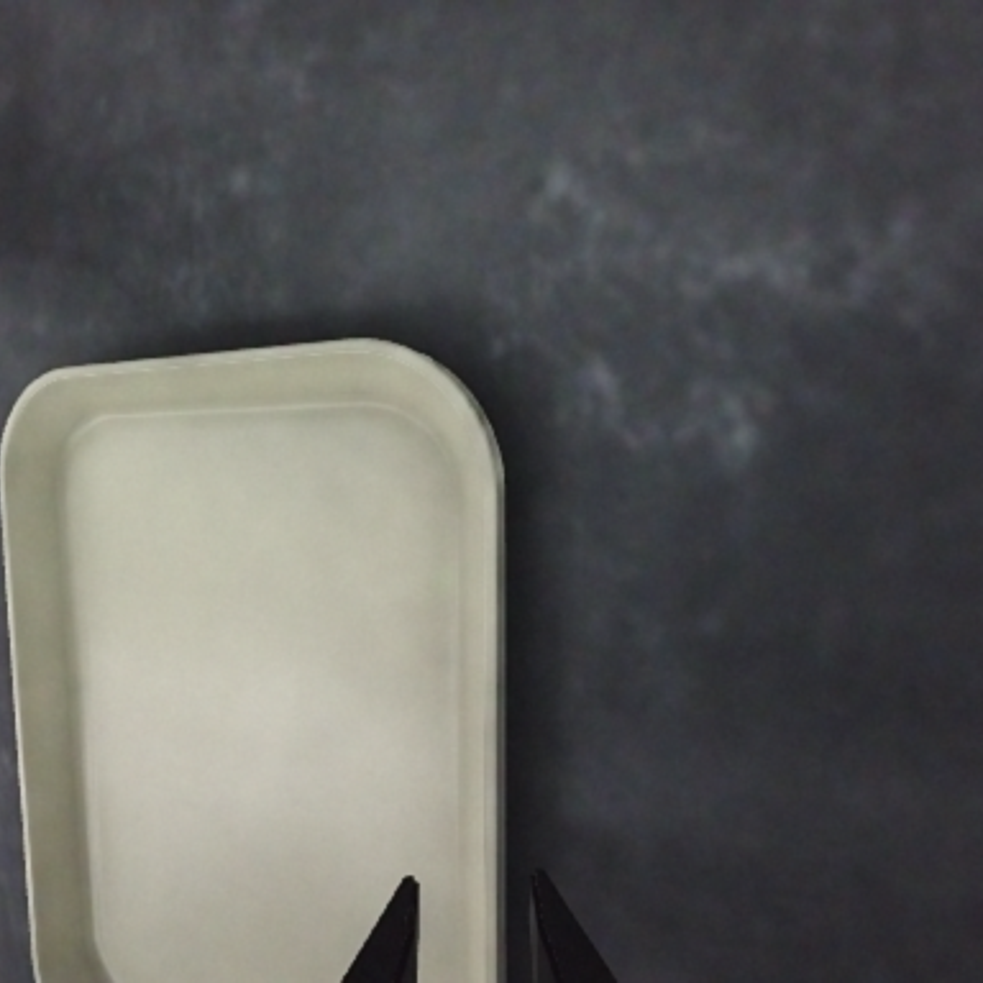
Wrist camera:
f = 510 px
**Operator question: how far should I jog the arm left/right and up/down to center on the point at <623, 60> in mm?**
32 mm to the right and 171 mm up

**Operator question: how far should I jog the arm left/right and up/down to center on the point at <776, 136> in mm?**
60 mm to the right and 149 mm up

**remaining TCP advance to the point at <623, 60> in mm?**
~25 mm

